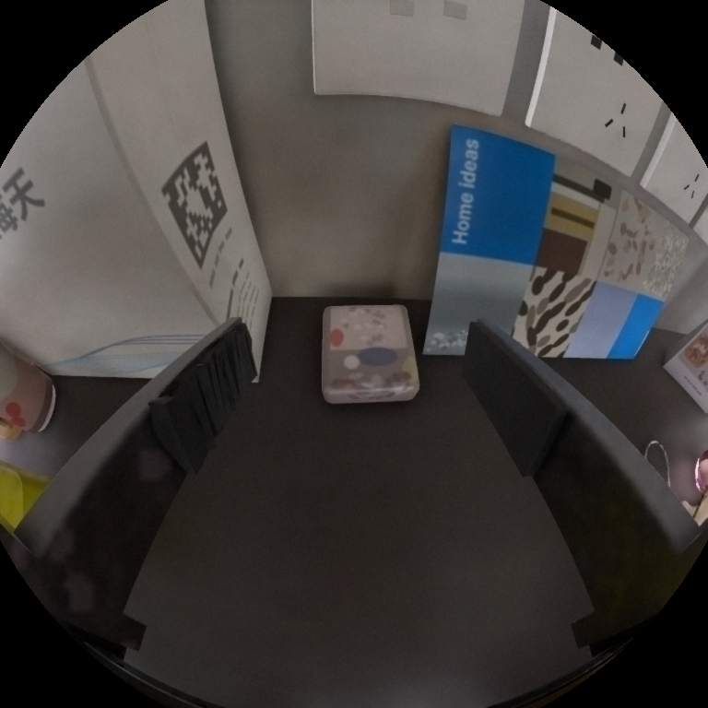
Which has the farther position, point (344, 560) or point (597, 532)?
point (344, 560)

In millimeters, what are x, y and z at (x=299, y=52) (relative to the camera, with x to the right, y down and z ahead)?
(-23, -126, 63)

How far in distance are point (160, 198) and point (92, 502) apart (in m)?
0.081

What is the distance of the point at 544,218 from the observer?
0.114 metres

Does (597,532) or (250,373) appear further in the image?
(250,373)

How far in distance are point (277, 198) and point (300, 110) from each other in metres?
0.053

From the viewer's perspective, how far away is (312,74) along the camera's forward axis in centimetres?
7.3

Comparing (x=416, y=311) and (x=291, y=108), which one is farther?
(x=416, y=311)

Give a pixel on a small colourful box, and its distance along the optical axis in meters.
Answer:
[375,350], 0.156 meters

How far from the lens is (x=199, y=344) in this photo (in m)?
0.063

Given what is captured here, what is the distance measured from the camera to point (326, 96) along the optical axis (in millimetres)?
83

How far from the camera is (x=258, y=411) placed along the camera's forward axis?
6.23 inches

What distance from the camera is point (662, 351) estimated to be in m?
0.184

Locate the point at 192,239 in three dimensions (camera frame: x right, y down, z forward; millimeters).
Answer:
(-61, -43, 85)

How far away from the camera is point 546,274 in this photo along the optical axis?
0.135m

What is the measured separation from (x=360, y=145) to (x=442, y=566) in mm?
221

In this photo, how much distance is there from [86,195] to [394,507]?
0.184m

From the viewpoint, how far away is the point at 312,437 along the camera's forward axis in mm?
151

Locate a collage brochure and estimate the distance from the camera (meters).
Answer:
(542, 227), 0.117 meters
